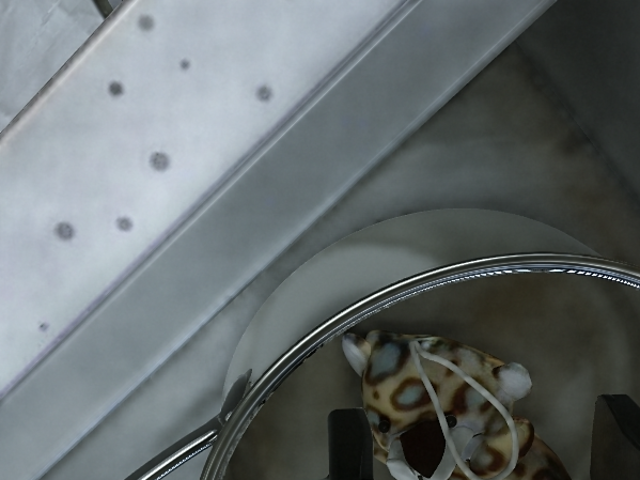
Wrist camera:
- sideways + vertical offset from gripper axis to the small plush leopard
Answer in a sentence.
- Adjust 9 millimetres left and 1 millimetre up.
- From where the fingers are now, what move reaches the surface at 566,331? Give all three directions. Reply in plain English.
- 34 millimetres right, 5 millimetres up and 52 millimetres forward, relative to the hand.
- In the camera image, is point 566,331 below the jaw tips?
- No.
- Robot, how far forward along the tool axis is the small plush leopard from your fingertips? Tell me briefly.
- Around 20 millimetres to go.
